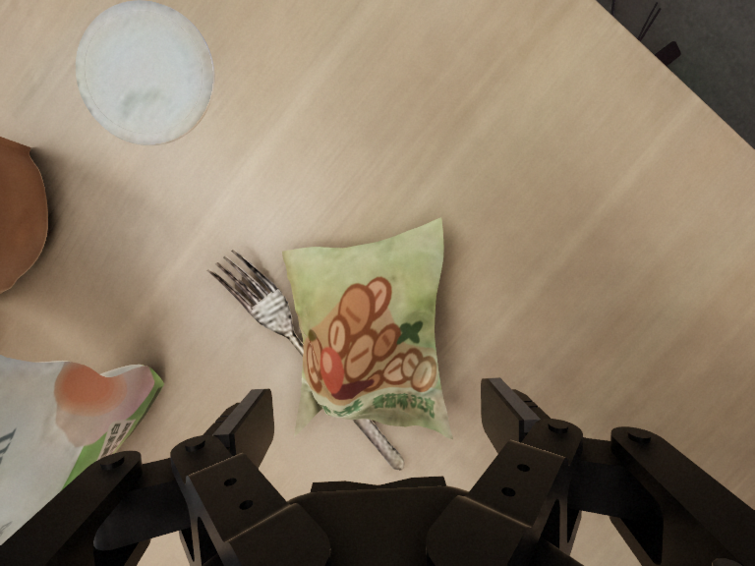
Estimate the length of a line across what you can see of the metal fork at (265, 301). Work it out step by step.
Physical size ≈ 2.4 cm
Edges: (251, 316), (279, 288)
Size in pixels = √((279 - 251)² + (316 - 288)²) = 40 px
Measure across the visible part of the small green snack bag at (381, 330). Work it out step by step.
Physical size ≈ 7.4 cm
Edges: (301, 335), (434, 328)
Size in pixels = √((434 - 301)² + (335 - 328)²) = 133 px
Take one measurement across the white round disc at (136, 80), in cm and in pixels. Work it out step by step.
Physical size ≈ 7.8 cm
Edges: (97, 120), (193, 24)
Size in pixels = √((193 - 97)² + (120 - 24)²) = 136 px
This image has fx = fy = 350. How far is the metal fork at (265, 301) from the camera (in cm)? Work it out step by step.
Distance from the camera = focal length × physical size / size in pixels = 350 × 2.4 / 40 = 21.0 cm
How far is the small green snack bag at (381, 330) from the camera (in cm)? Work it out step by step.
Distance from the camera = focal length × physical size / size in pixels = 350 × 7.4 / 133 = 19.5 cm
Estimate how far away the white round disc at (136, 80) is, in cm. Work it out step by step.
Distance from the camera = focal length × physical size / size in pixels = 350 × 7.8 / 136 = 20.1 cm
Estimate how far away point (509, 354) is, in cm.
21.9
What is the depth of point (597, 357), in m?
0.220
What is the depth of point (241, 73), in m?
0.201
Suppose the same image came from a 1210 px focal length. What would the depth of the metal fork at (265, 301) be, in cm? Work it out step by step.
Distance from the camera = focal length × physical size / size in pixels = 1210 × 2.4 / 40 = 72.6 cm
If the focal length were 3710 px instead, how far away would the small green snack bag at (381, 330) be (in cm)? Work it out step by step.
Distance from the camera = focal length × physical size / size in pixels = 3710 × 7.4 / 133 = 206.4 cm
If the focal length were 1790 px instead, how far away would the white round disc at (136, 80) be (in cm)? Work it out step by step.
Distance from the camera = focal length × physical size / size in pixels = 1790 × 7.8 / 136 = 102.7 cm
